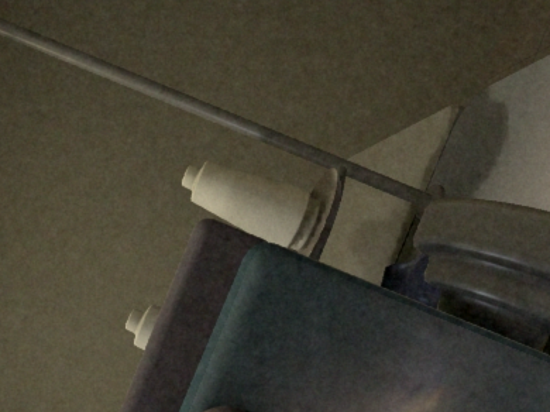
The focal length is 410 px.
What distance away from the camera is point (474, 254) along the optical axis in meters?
0.173

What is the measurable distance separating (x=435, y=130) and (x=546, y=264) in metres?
0.425

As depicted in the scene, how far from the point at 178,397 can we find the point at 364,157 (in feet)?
2.332

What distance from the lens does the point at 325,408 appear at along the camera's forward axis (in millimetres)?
119

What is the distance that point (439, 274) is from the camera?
0.616ft

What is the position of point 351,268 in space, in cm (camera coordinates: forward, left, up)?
(61.3, -10.3, -9.5)

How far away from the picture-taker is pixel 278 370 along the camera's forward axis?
11.7 cm

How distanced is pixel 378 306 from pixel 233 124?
0.346 meters

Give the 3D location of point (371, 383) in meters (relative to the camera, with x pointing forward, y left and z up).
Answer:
(0.122, -0.027, -0.052)

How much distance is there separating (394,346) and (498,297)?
0.067 metres

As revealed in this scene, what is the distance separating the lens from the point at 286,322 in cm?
11.9

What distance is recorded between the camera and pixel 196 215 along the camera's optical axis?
1981 millimetres

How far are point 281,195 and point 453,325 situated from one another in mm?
280

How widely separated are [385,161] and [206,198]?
365 mm

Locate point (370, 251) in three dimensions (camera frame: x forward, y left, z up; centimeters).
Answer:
(57.8, -12.0, -6.6)

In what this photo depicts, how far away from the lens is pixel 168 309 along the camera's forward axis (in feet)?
0.393

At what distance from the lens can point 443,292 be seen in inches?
7.72

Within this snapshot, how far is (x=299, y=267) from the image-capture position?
4.79 inches
